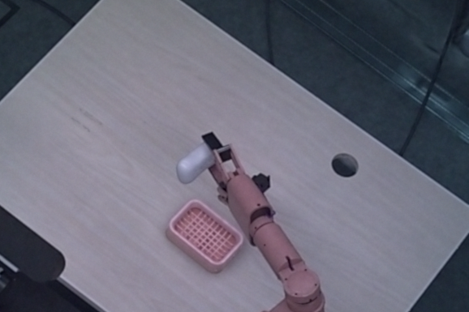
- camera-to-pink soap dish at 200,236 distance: 3.2 m
